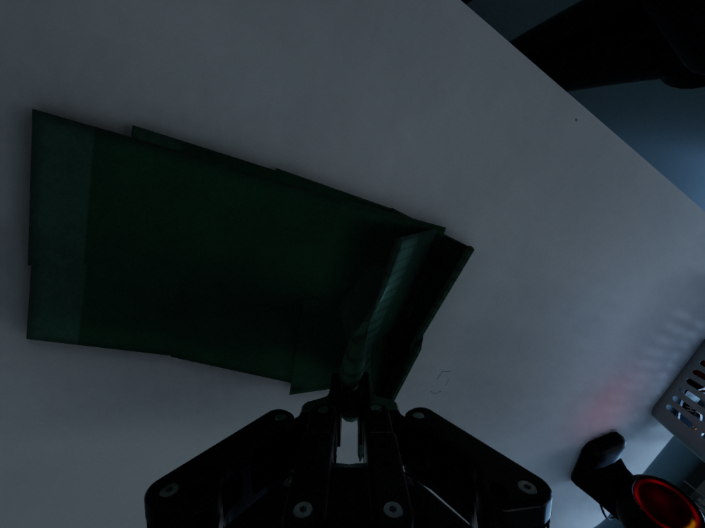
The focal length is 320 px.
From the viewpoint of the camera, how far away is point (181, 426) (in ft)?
0.824

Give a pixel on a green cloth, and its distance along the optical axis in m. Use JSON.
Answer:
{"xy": [160, 201], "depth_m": 0.180}

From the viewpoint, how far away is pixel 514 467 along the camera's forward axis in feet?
0.366

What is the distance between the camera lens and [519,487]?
0.339 feet

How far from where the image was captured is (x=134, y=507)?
265mm

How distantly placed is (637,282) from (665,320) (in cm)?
12.3

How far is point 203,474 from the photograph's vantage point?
110mm

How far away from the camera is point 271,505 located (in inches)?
3.95

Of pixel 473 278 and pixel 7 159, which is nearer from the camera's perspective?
pixel 7 159

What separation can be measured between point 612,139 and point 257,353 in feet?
1.159

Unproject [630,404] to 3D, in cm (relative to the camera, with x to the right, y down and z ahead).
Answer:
(44.6, 22.6, 52.1)

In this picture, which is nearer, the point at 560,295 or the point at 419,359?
the point at 419,359

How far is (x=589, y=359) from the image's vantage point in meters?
0.423

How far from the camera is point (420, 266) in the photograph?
0.242 m

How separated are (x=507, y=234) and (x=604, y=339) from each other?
0.256 m

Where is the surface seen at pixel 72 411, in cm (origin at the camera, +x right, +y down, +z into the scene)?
(-18.8, 9.9, 21.8)

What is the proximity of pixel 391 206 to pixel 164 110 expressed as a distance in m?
0.151

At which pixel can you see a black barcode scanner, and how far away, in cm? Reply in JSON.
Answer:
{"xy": [657, 493], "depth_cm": 46.8}

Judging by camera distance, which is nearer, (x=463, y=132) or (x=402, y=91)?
(x=402, y=91)
